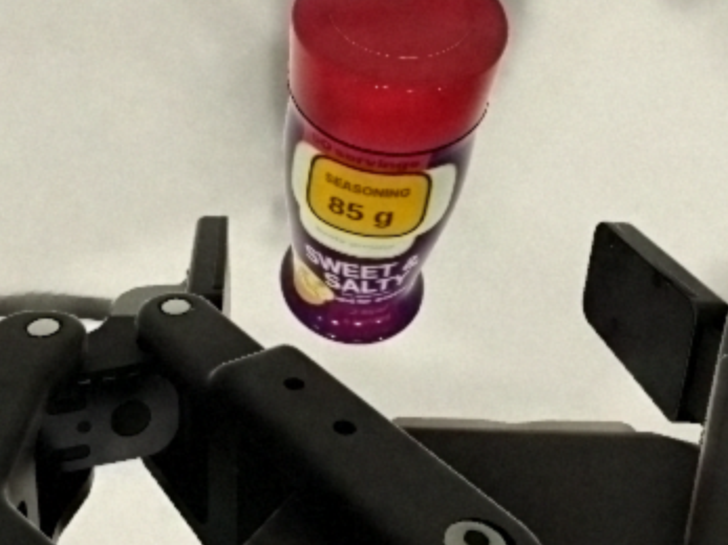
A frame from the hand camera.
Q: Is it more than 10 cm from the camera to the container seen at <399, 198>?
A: yes
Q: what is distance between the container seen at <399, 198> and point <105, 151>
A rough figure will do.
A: 11 cm
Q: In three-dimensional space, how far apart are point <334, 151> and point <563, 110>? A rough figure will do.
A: 9 cm
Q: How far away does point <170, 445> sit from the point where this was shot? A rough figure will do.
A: 12 cm
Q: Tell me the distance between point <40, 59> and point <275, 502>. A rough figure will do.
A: 16 cm
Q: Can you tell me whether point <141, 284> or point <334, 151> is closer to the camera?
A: point <334, 151>
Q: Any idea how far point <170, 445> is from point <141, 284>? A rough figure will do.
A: 20 cm
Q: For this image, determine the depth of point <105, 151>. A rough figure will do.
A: 24 cm
